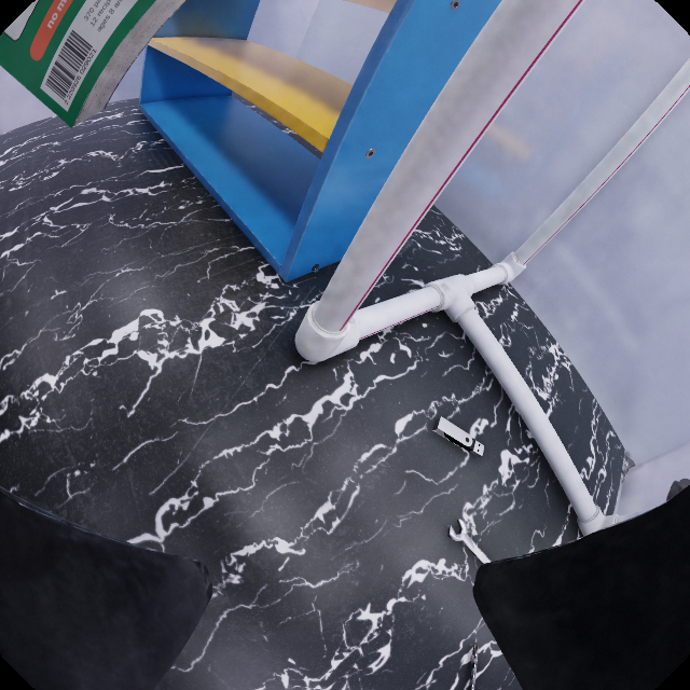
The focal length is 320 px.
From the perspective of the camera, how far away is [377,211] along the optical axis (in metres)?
0.145

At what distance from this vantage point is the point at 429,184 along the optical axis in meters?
0.124

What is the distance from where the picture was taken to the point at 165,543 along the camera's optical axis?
0.150 meters

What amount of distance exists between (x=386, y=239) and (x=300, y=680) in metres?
0.279

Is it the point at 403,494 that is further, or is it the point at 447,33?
the point at 403,494

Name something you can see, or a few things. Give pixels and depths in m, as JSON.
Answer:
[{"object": "spanner", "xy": [464, 527], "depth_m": 0.226}, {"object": "memory stick", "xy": [441, 430], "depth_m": 0.265}, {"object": "white pipe stand", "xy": [421, 177], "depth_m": 0.122}]

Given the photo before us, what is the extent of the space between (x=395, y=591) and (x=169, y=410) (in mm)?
209

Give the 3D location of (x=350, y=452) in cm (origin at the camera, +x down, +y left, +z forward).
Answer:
(8.1, -0.4, 23.3)

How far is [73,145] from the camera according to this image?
11.26 inches

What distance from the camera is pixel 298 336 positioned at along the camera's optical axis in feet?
0.791

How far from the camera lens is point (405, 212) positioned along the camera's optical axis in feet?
0.451

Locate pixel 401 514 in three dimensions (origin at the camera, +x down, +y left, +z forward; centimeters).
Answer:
(13.1, -4.4, 21.9)

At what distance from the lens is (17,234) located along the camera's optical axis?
0.639ft

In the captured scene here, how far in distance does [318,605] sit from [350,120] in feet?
1.039

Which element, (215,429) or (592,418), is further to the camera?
(592,418)

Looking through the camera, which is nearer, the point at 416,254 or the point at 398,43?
the point at 398,43

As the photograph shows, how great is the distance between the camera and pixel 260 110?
1.695 feet

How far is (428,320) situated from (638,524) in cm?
33.2
